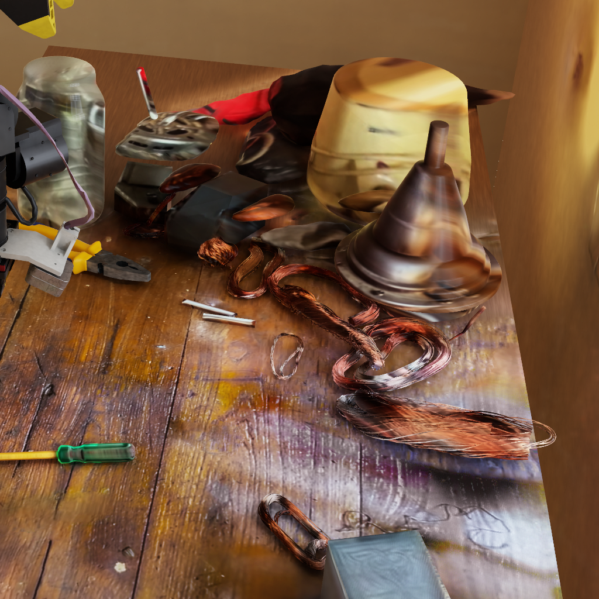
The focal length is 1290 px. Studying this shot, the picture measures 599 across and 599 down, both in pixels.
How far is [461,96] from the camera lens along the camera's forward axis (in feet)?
5.42

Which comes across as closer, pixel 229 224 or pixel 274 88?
pixel 229 224

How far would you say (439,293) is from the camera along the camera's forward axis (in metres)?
1.48

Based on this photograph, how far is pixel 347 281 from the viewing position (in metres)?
1.51

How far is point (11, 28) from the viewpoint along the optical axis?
2731 mm

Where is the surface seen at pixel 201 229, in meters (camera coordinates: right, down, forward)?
(-0.120, -0.086, 1.581)

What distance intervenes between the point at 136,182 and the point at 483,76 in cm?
129.0

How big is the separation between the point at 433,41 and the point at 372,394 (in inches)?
60.47

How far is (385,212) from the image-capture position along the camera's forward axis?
59.77 inches

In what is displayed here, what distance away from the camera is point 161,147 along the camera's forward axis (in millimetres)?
1625

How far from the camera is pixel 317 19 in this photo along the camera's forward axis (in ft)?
8.82

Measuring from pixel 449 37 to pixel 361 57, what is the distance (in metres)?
0.19

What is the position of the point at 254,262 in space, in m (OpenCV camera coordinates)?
(-0.054, -0.044, 1.569)

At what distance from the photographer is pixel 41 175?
135.9 centimetres

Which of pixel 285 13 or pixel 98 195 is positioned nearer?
pixel 98 195

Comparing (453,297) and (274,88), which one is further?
(274,88)

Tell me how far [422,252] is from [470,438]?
0.909 ft
